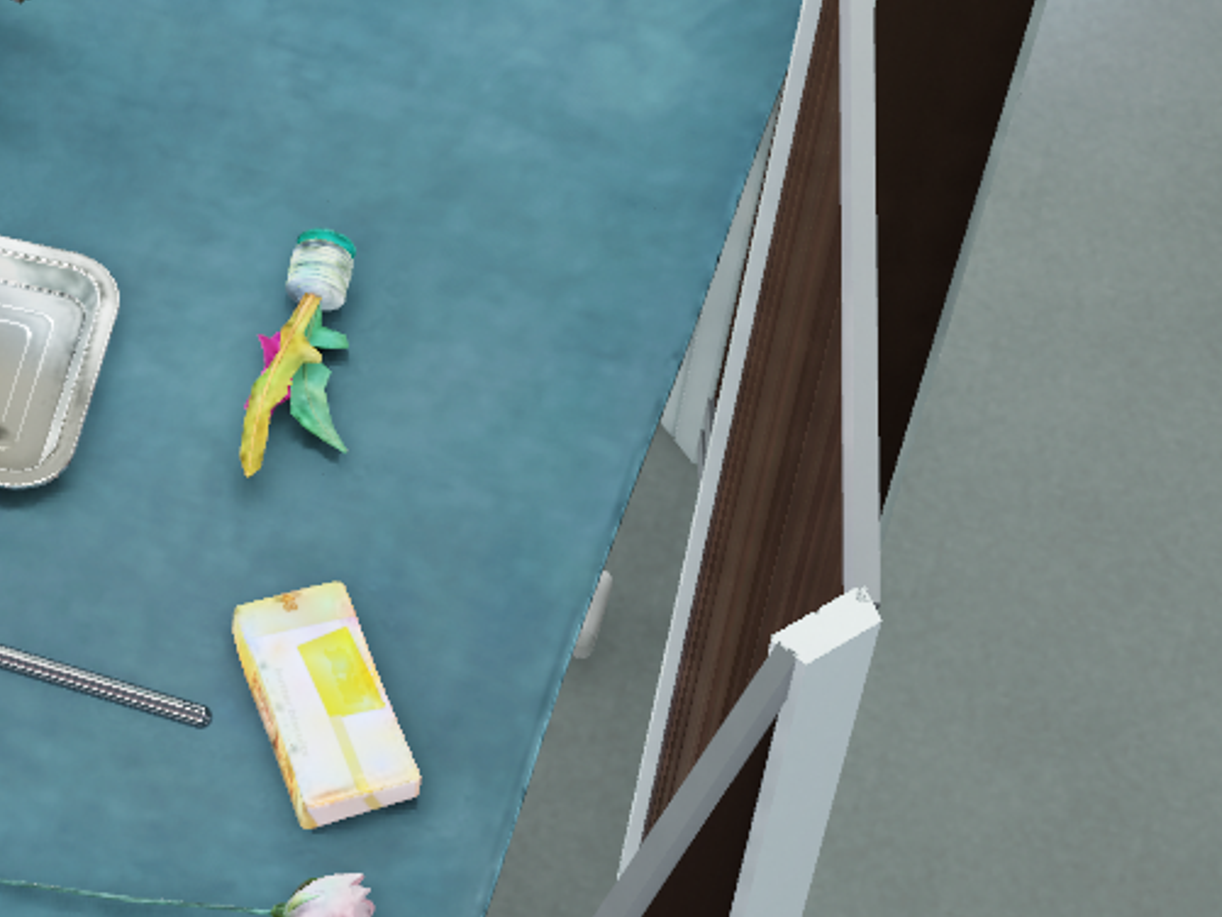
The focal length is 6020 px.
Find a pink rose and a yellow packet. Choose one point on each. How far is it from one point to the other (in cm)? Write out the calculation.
Pink rose: pixel (320, 915), depth ≈ 342.8 cm
Yellow packet: pixel (340, 720), depth ≈ 352.7 cm
Offset across the image ≈ 11.0 cm
Depth offset = 352.7 - 342.8 = 9.9 cm
Total distance = √(offset across the image² + depth offset²) = √(11.0² + 9.9²) = 14.8 cm
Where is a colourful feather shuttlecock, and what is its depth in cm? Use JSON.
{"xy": [303, 369], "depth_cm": 367.2}
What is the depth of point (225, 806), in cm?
351.3
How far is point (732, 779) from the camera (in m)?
2.365
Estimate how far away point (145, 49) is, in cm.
382.5
